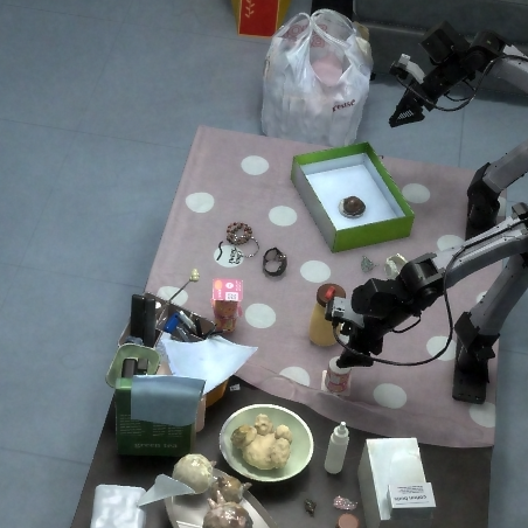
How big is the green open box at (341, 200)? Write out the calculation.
True span ≈ 22.4 cm
Edges: (312, 218), (389, 174)
Span in the image = √((389 - 312)² + (218 - 174)²) = 89 px
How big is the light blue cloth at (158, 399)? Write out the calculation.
True span ≈ 12.8 cm
Edges: (130, 398), (198, 402)
Span in the image = √((198 - 130)² + (402 - 398)²) = 68 px
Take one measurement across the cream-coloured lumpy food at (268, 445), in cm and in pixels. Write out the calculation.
True span ≈ 12.2 cm
Edges: (237, 428), (289, 457)
Span in the image = √((289 - 237)² + (457 - 428)²) = 60 px
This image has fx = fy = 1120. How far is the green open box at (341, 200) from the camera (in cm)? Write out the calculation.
Depth = focal length · true span / span in the image = 1120 · 22.4 / 89 = 281.9 cm
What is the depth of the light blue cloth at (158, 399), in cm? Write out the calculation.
Depth = focal length · true span / span in the image = 1120 · 12.8 / 68 = 210.8 cm
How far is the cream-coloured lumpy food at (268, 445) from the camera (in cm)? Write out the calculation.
Depth = focal length · true span / span in the image = 1120 · 12.2 / 60 = 227.7 cm
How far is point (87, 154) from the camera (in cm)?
350.0
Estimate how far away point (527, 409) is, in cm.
294.1
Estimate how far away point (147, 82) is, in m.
3.741
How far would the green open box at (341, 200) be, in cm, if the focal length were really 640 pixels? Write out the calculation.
Depth = focal length · true span / span in the image = 640 · 22.4 / 89 = 161.1 cm
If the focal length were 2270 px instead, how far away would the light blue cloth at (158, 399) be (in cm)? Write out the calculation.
Depth = focal length · true span / span in the image = 2270 · 12.8 / 68 = 427.3 cm
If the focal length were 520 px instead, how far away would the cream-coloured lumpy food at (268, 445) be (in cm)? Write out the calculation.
Depth = focal length · true span / span in the image = 520 · 12.2 / 60 = 105.7 cm
